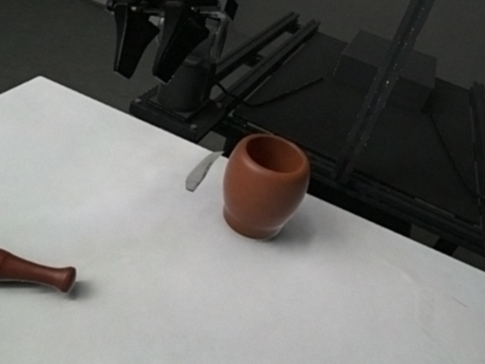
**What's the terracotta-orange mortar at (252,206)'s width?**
9.9 centimeters

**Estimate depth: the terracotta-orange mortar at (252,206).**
Its depth is about 52.0 centimeters.

